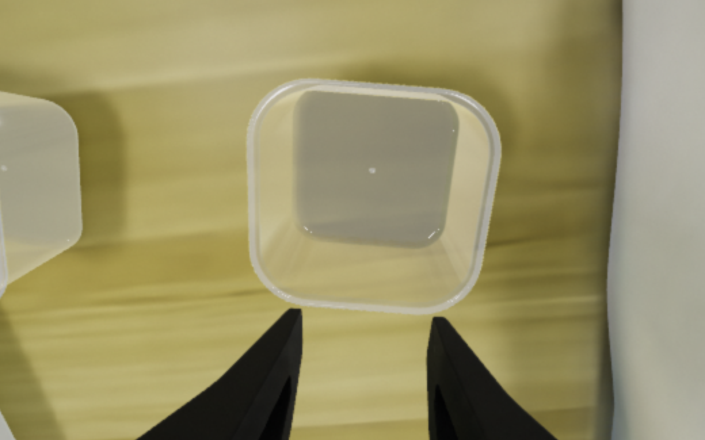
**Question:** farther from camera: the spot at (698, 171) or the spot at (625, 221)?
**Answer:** The spot at (625, 221).

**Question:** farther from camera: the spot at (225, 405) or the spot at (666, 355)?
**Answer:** The spot at (666, 355).

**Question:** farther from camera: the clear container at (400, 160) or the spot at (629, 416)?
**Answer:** The spot at (629, 416).

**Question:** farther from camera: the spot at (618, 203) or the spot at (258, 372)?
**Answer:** The spot at (618, 203).

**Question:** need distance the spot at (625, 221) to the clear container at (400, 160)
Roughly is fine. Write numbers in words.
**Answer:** Eleven centimetres.

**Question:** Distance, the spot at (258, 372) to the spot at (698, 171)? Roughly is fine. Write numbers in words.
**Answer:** Seventeen centimetres.

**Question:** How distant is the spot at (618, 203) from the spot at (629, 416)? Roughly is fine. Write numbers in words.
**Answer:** Thirteen centimetres.

